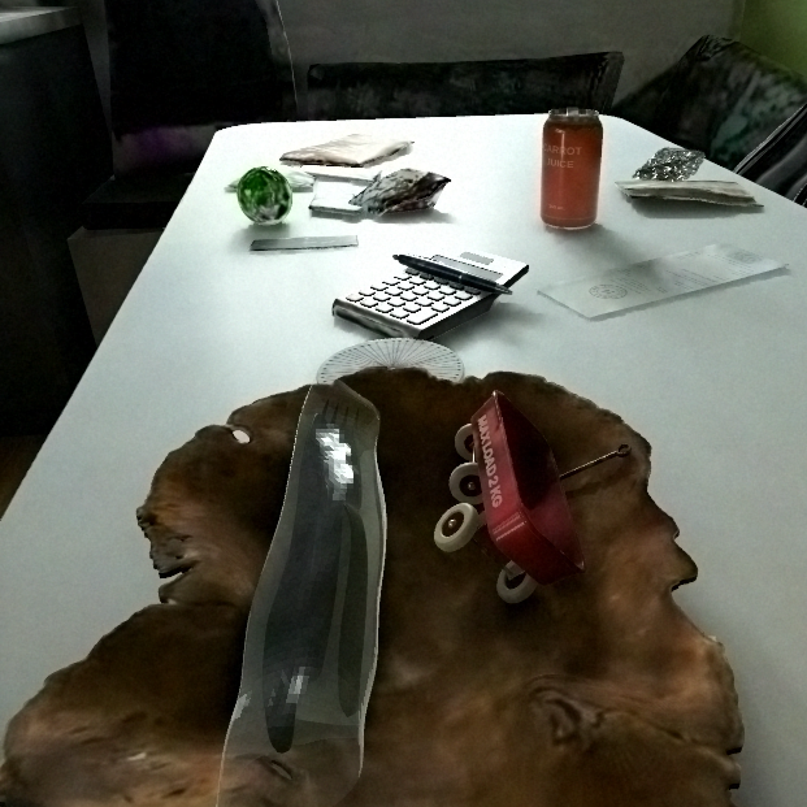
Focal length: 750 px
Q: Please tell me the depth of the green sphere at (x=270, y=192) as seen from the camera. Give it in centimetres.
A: 82.2 centimeters.
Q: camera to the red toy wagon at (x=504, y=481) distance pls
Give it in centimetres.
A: 31.0 centimeters.
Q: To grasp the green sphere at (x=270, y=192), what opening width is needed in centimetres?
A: 6.0 centimeters.
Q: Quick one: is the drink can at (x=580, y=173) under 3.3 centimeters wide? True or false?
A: False.
